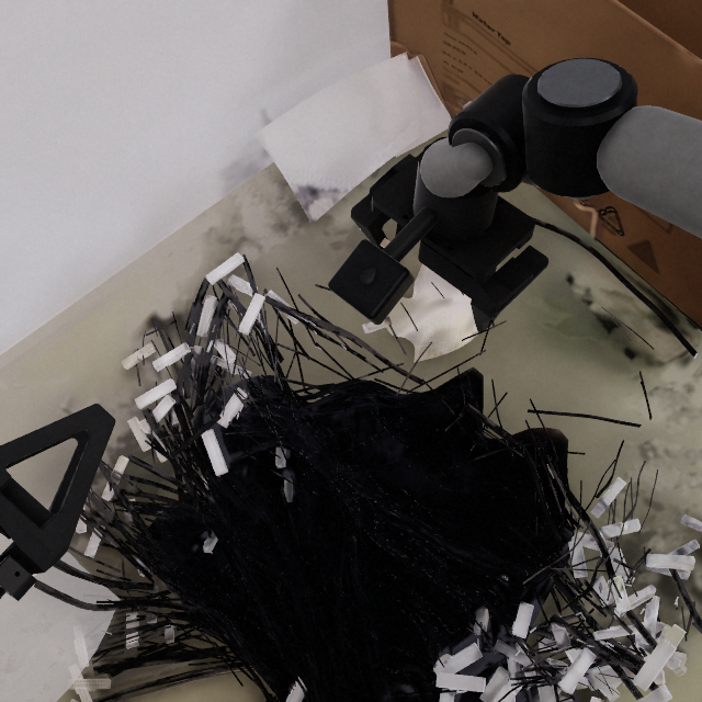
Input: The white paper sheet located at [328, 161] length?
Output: 0.151 meters.
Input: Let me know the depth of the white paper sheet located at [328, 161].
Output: 0.931 meters.
